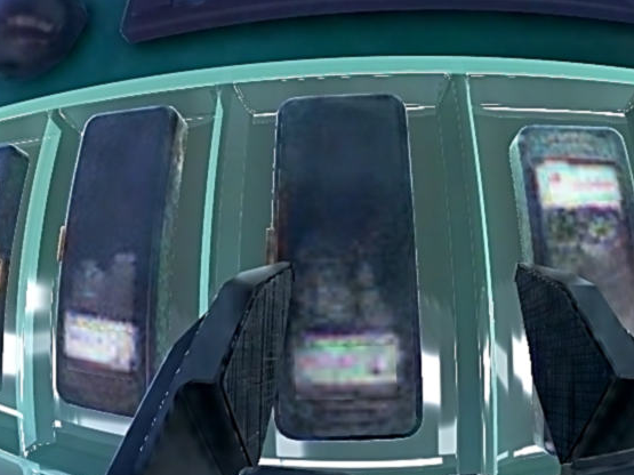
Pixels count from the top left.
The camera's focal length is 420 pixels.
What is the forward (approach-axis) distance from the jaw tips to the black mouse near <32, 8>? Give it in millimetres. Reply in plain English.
In the pointing direction, the distance still to close between the jaws and the black mouse near <32, 8> is 87 millimetres.
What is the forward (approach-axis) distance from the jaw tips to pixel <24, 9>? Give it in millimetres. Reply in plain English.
In the pointing direction, the distance still to close between the jaws and pixel <24, 9> is 84 millimetres.
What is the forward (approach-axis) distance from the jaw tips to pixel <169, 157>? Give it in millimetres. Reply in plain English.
In the pointing direction, the distance still to close between the jaws and pixel <169, 157> is 42 millimetres.
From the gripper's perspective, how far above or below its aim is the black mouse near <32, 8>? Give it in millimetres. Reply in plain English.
According to the wrist camera, the black mouse near <32, 8> sits relative to the claw's center line at 86 millimetres up.
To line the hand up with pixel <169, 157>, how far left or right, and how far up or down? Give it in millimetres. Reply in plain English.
The gripper is lined up with pixel <169, 157> once it moves 84 millimetres to the left and 14 millimetres up.
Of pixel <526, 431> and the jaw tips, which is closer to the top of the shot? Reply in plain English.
The jaw tips are nearer the top of the shot than pixel <526, 431>.
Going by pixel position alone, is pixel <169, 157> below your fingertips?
No.
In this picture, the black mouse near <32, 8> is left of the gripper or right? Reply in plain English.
Compared with the jaws, the black mouse near <32, 8> is off to the left.
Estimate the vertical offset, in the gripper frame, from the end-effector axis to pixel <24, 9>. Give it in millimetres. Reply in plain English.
Viewed through the wrist-mounted camera, pixel <24, 9> is displaced vertically from the gripper's boresight by 87 millimetres up.
